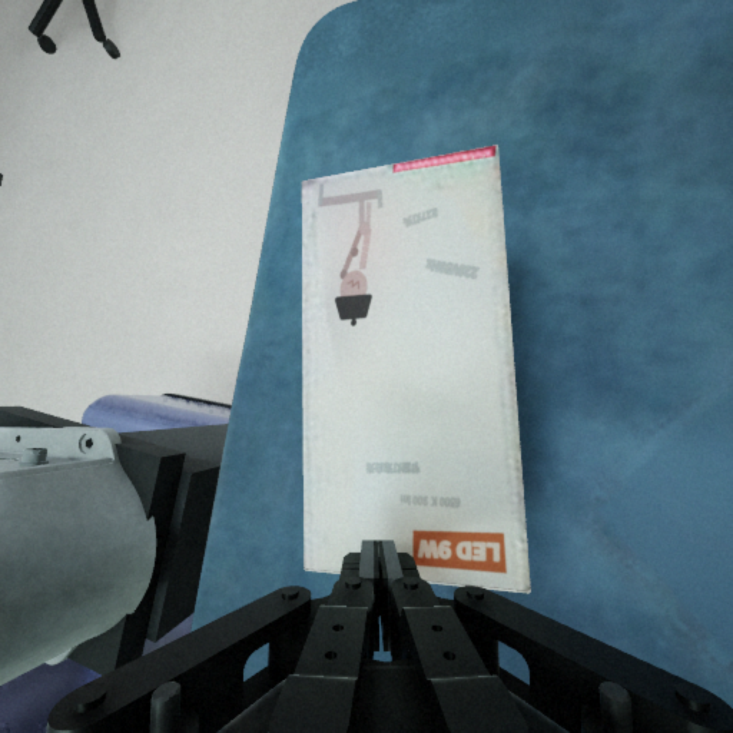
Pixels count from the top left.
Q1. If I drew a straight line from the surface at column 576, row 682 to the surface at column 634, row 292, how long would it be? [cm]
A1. 23.4 centimetres.

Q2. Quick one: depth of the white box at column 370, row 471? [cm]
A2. 17.5 centimetres.

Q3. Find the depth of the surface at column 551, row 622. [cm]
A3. 9.2 centimetres.

